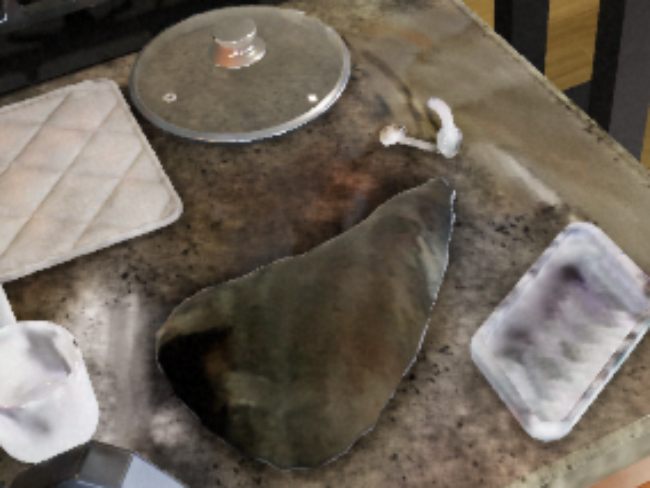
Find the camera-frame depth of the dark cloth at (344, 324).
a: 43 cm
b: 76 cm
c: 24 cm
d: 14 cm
b
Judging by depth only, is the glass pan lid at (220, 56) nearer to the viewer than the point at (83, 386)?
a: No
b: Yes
a
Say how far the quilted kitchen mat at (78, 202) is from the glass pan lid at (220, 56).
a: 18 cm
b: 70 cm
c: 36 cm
a
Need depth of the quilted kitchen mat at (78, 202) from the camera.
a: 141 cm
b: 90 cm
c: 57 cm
b
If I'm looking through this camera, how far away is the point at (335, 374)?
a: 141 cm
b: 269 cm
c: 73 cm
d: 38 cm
c
